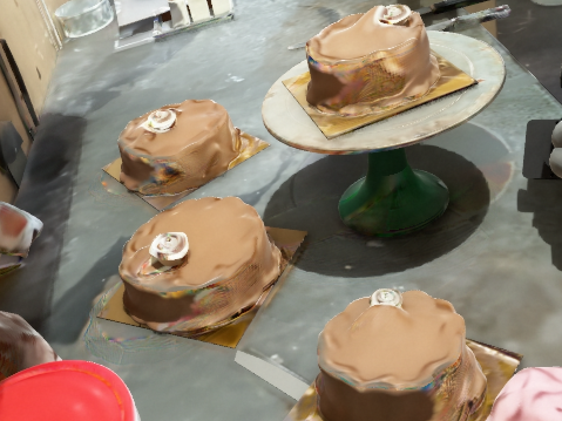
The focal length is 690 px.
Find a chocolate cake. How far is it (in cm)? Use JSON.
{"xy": [359, 58], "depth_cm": 71.6}
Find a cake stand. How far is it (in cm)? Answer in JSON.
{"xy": [398, 188], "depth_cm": 84.5}
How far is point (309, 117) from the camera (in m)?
0.773
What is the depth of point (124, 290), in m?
0.900
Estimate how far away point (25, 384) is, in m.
0.654
